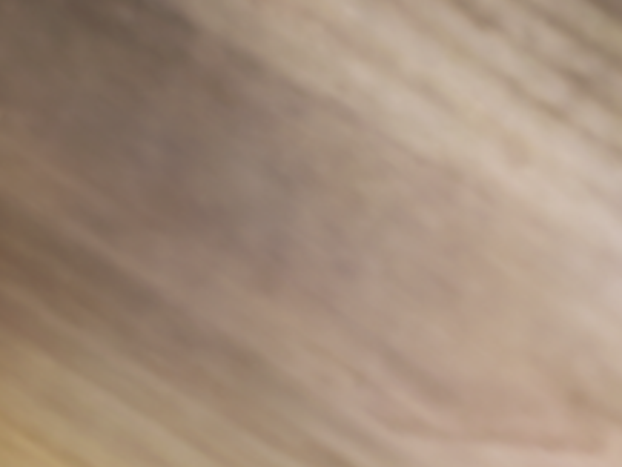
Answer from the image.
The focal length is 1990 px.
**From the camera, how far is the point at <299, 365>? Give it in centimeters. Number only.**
24.1

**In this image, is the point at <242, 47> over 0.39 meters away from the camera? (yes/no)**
no

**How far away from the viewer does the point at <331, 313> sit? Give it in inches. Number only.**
9.3

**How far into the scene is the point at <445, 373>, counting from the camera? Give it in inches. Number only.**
9.3

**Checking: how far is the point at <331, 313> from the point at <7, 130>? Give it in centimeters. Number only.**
4.4

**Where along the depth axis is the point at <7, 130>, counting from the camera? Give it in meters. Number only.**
0.232

